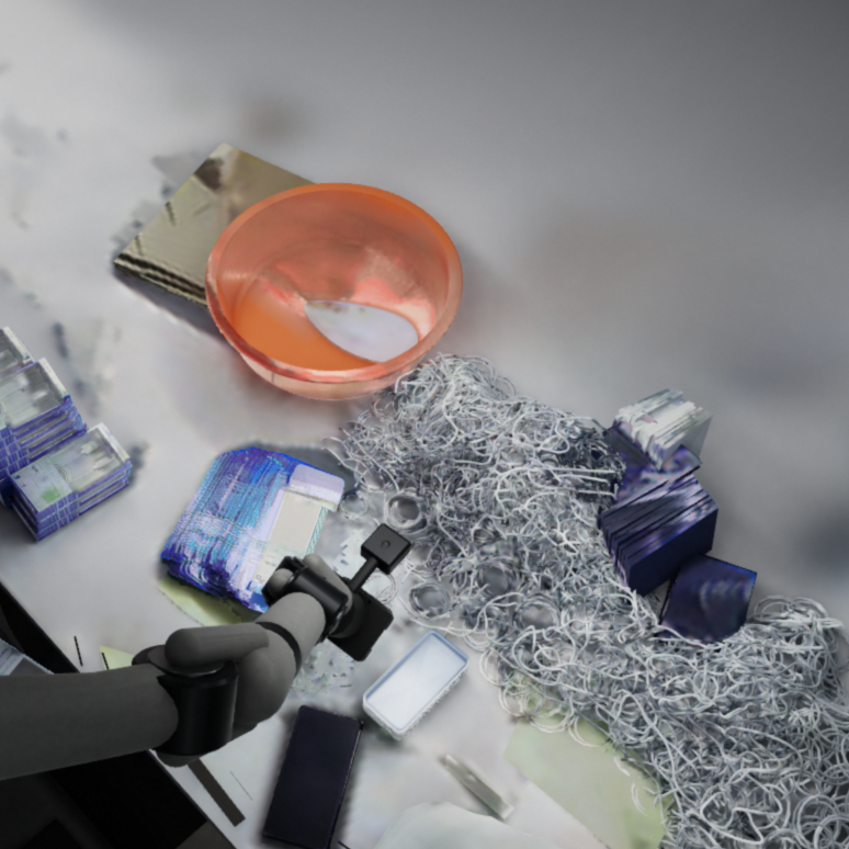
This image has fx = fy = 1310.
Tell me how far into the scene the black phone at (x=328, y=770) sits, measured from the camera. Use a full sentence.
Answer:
From the look of it, the black phone at (x=328, y=770) is 1.52 m from the camera.
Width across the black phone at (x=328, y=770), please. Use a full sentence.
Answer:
The span of the black phone at (x=328, y=770) from edge to edge is 0.08 m.
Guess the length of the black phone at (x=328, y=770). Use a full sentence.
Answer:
Tip to tip, the black phone at (x=328, y=770) measures about 0.16 m.
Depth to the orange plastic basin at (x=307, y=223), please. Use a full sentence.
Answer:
The distance from the camera to the orange plastic basin at (x=307, y=223) is 1.92 m.
